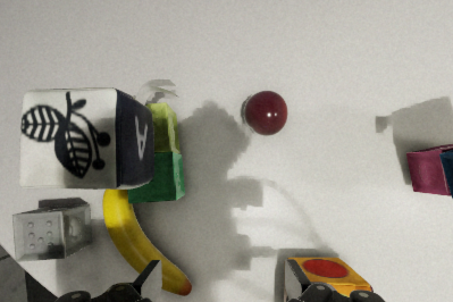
Query: remaining TCP advance to the dark red plum at [268, 112] (inches)?
Result: 3.8 in
Query: Tell me how much farther the gripper must advance to line up with the surface at [437, 9]. Answer in inches.
Result: 6.1 in
Query: Guess how far the surface at [8, 189] is from the lens. Answer in inches.
Result: 12.2 in
